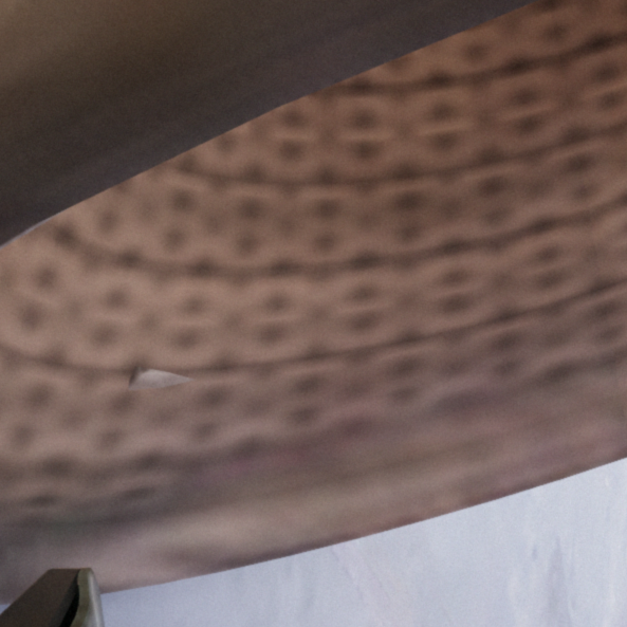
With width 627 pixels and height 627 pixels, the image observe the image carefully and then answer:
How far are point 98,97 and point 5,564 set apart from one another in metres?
0.310

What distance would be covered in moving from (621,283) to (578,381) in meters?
0.049

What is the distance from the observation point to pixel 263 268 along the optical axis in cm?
43.9

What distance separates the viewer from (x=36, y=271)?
0.360 metres

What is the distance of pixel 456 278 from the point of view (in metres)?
0.473

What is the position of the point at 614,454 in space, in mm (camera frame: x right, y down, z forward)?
(142, 66, 506)

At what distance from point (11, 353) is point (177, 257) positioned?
0.078 m

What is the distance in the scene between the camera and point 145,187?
394 millimetres

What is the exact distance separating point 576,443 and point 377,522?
0.330 ft

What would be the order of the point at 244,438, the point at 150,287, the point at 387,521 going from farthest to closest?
the point at 387,521, the point at 244,438, the point at 150,287

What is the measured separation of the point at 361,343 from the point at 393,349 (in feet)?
0.053

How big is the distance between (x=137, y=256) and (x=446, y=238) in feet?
0.468

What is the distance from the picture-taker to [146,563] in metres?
0.437

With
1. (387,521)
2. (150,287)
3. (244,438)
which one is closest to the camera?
(150,287)

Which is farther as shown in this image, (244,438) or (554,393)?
(554,393)

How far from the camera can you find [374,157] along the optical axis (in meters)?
0.460

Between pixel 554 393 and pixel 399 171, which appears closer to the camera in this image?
pixel 399 171

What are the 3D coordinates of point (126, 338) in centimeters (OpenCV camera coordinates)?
(-7.0, 0.9, 40.5)

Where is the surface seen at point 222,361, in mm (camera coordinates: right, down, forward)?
(-37, 19, 436)

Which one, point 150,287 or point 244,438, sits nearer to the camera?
point 150,287

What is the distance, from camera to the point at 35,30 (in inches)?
4.40

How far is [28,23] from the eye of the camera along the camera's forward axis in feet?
0.369

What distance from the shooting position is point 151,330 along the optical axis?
1.351ft
